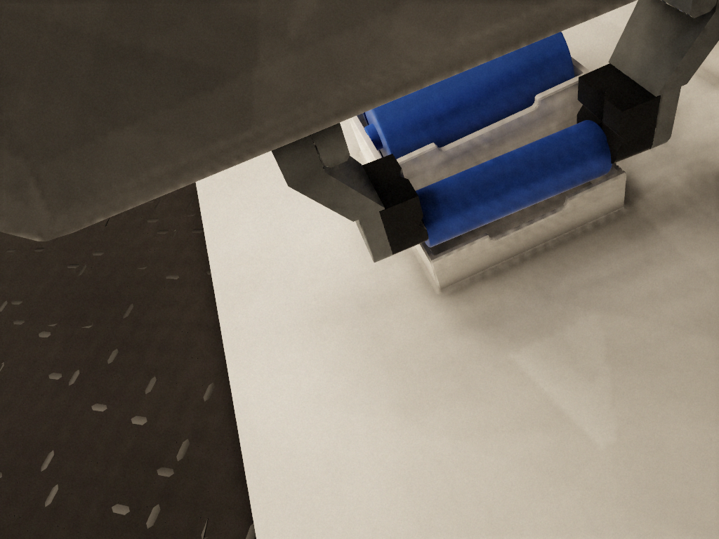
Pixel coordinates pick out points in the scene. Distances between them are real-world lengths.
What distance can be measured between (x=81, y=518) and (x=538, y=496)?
0.117 meters

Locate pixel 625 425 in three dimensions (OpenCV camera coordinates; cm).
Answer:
(5.6, 3.3, 11.6)

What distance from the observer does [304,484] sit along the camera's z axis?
129 millimetres

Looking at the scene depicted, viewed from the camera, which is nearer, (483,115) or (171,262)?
(483,115)

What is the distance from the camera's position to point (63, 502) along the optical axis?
15.2cm

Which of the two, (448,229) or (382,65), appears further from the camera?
(448,229)

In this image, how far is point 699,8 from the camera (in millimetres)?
109

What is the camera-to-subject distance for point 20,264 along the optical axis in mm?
229

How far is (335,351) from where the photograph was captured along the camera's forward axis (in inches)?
5.87

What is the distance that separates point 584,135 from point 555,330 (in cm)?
4.8

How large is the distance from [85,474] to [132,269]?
77mm

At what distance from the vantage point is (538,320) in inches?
5.39

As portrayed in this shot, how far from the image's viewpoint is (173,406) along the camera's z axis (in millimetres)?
162

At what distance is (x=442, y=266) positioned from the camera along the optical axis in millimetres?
144

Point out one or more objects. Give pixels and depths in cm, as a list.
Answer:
- thin blue rod (469, 192): 13.5 cm

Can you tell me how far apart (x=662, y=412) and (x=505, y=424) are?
0.104 ft

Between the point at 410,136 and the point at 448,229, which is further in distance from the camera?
the point at 410,136

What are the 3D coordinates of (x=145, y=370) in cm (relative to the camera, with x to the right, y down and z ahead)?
(-6.7, 3.2, 17.3)
